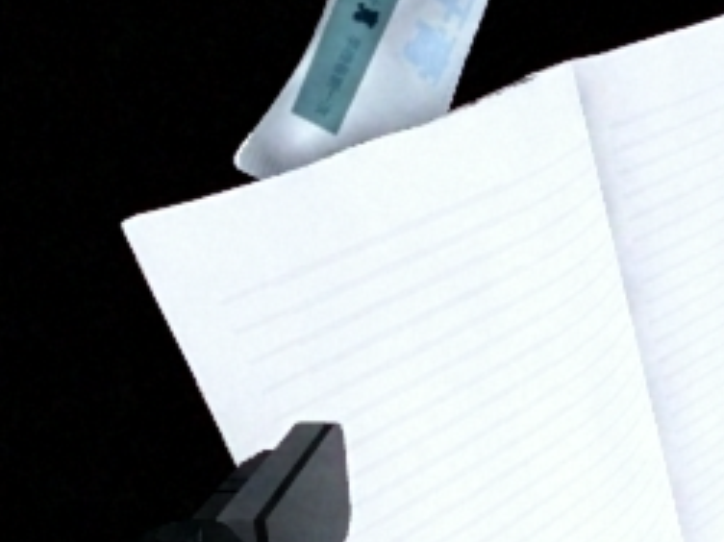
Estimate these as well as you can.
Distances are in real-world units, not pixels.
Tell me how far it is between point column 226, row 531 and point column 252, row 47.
14 centimetres
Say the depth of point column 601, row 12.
28 centimetres
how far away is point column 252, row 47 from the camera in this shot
22 centimetres
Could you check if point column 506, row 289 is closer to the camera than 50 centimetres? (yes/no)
yes
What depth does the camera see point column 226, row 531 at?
11 centimetres
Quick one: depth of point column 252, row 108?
22 centimetres
